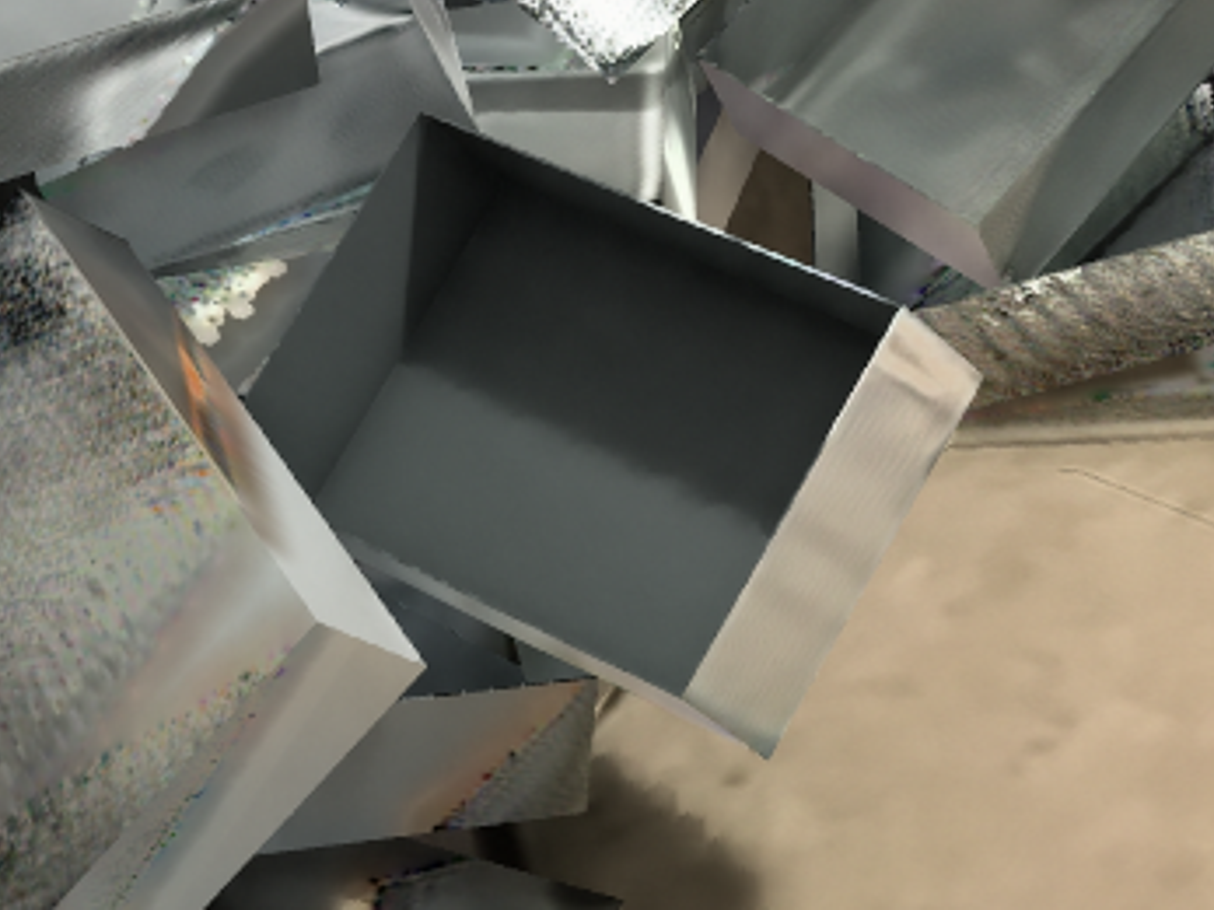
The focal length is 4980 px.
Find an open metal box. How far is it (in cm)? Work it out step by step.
Location: (620, 456)
Endpoints: (496, 625), (695, 220)
Span in the image = √((695 − 496)² + (625 − 220)²) = 451 px
True span ≈ 13.5 cm
Distance from the camera = focal length × true span ÷ span in the image = 4980 × 13.5 ÷ 451 = 149.1 cm
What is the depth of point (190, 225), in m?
1.56
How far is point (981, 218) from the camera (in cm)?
168.4
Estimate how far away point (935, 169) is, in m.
1.70
